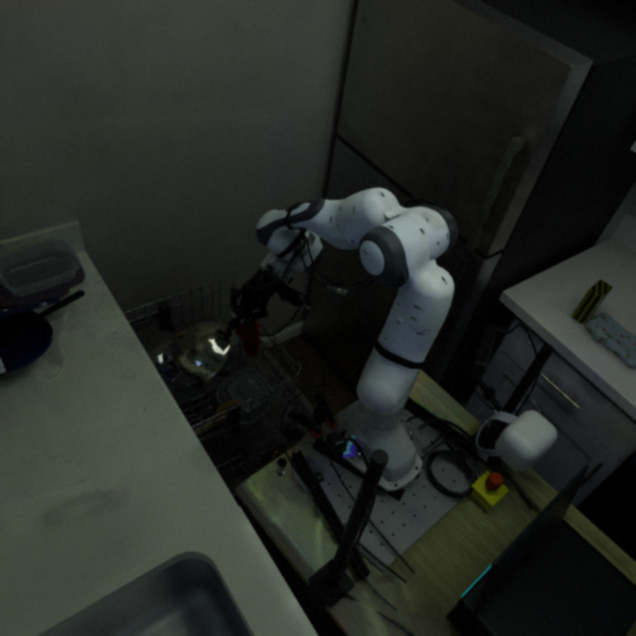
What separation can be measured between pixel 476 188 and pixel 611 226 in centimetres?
89.4

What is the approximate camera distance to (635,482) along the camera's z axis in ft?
5.68

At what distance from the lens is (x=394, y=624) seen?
1306 millimetres

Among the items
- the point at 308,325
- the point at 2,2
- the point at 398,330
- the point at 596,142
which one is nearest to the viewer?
the point at 398,330

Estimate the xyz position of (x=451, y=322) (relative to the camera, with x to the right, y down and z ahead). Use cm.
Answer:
(44.5, 1.5, 190.8)

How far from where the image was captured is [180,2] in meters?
1.47

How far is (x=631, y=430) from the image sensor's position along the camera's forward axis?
1.70 m

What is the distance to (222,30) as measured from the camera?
5.201ft

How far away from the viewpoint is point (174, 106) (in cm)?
165.8

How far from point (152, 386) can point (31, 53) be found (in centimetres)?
85.0

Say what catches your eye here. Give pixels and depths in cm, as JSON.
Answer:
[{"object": "bowl", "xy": [206, 337], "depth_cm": 148.6}, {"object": "clear container", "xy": [14, 266], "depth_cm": 165.6}, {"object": "patterned cloth", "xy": [608, 330], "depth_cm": 179.7}, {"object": "refrigerator door", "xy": [466, 83], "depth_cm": 151.2}]

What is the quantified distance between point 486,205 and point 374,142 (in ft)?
1.70

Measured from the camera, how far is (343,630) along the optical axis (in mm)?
1288

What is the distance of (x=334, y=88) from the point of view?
1957 mm

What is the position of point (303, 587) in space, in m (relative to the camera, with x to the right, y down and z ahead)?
(-0.052, 0.979, 2.079)

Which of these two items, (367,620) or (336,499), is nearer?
(367,620)

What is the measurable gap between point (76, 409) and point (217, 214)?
0.89m

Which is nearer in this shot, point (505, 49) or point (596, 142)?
point (505, 49)
